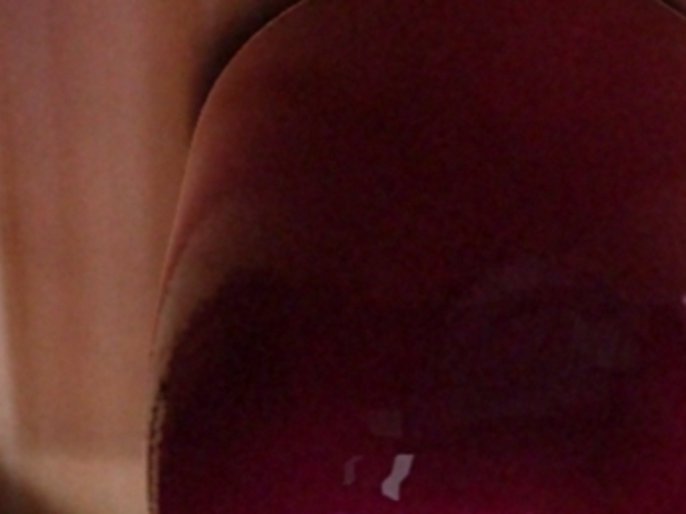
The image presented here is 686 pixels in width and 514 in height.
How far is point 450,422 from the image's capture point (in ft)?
0.263

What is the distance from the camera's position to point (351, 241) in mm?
86

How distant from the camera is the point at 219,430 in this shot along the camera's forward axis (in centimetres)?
8.5

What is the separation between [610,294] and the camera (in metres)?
0.083

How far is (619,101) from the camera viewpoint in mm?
92

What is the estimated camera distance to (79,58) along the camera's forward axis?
0.365 feet

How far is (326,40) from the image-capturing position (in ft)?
0.326

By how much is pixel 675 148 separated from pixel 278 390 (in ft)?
0.086

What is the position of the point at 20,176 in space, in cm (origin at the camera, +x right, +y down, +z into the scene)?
(-2.2, -0.6, 11.8)

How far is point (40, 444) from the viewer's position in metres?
0.136

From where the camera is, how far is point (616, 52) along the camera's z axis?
95 millimetres

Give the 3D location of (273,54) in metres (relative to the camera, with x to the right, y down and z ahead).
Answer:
(-0.004, -0.012, 0.102)

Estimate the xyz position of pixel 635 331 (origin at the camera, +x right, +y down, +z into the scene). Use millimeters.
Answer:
(14, 4, 82)
